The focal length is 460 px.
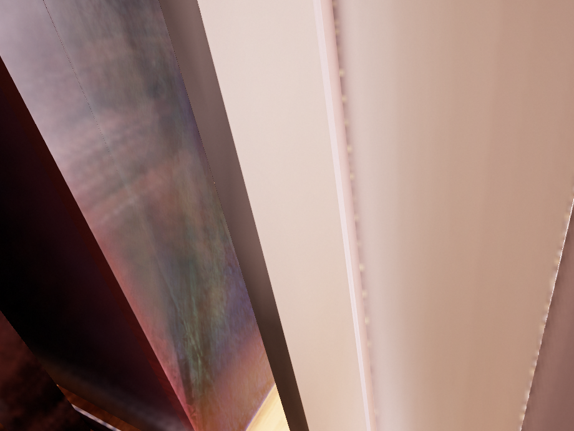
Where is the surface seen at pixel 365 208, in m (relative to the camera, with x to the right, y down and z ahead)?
(0.047, -0.004, 0.281)

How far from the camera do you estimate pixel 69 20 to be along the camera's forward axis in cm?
59.3

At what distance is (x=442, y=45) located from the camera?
0.680 feet

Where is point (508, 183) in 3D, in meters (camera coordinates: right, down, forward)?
(0.109, -0.015, 0.230)

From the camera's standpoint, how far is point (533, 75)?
7.77 inches

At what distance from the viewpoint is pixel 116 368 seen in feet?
3.291

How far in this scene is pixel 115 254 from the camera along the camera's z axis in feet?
2.354

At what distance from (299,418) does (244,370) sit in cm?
87.1

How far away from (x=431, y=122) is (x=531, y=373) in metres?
0.182

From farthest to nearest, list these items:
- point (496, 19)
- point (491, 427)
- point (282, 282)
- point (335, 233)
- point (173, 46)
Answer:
point (491, 427) → point (335, 233) → point (282, 282) → point (496, 19) → point (173, 46)

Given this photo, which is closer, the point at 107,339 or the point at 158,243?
the point at 158,243

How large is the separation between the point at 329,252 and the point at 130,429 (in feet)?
4.105

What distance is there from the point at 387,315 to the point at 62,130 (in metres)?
0.497

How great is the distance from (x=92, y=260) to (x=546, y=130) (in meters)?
0.691

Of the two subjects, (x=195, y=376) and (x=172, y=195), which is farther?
(x=195, y=376)

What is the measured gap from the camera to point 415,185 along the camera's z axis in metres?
0.255

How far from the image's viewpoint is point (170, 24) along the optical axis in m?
0.158

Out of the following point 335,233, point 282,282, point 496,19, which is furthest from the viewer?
point 335,233

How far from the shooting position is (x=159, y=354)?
842 millimetres

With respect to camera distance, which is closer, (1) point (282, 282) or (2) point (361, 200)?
(1) point (282, 282)

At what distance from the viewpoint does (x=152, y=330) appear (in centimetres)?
81.6

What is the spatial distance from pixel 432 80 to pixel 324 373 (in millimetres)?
187

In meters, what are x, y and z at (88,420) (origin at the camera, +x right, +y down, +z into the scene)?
(-0.545, 0.560, 1.254)
